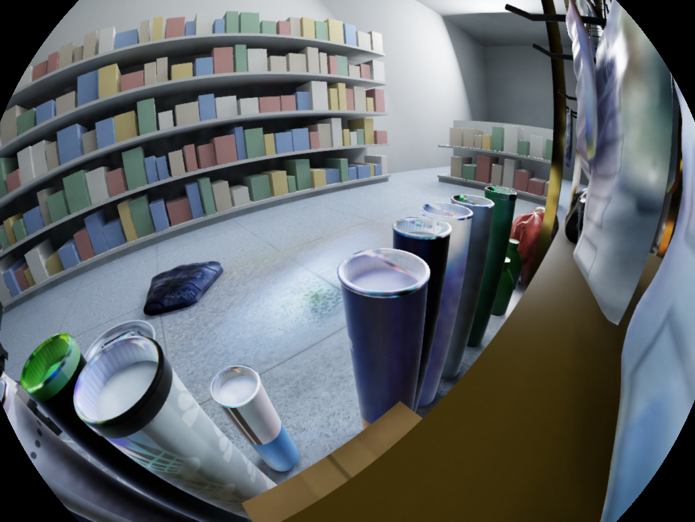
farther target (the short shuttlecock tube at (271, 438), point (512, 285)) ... point (512, 285)
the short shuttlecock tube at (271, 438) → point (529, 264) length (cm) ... 95
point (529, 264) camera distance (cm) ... 79
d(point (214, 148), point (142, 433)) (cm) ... 190
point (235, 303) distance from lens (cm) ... 83
